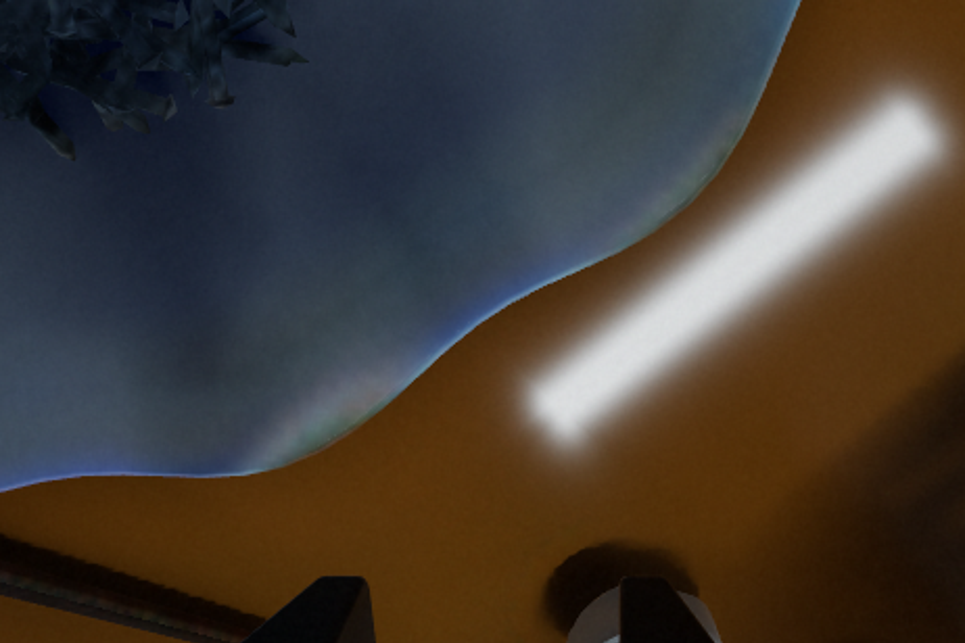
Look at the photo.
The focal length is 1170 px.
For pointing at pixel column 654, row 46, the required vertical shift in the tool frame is up.
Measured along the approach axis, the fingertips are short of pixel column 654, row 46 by 3cm.
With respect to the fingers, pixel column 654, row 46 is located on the right.
